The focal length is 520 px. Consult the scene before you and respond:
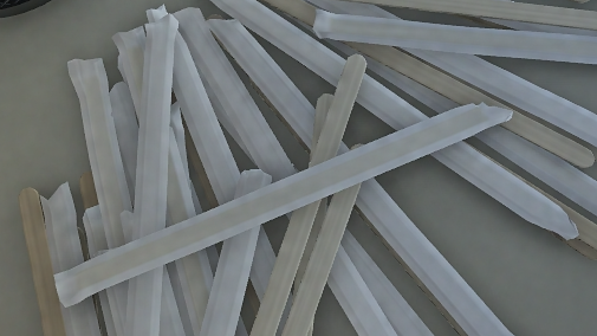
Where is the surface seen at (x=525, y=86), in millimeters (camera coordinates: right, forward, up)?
(75, 184, 27)

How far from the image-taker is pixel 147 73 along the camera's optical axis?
0.170 meters

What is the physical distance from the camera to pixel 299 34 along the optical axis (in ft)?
0.596

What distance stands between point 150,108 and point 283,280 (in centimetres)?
7.0

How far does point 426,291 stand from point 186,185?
0.083m

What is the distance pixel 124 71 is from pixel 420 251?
113mm

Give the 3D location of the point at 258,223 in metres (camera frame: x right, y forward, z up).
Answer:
(-0.012, 0.159, -0.017)

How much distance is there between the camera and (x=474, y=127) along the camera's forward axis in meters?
0.171

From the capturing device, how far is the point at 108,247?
0.528ft

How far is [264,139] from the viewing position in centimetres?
17.3

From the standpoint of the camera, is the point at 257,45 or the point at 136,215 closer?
the point at 136,215

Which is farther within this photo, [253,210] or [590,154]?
[590,154]

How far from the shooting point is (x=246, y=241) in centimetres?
15.9

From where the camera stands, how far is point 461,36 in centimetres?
18.5

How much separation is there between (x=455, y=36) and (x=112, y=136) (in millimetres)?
121

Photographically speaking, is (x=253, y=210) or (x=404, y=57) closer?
(x=253, y=210)

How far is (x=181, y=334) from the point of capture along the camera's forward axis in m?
0.153
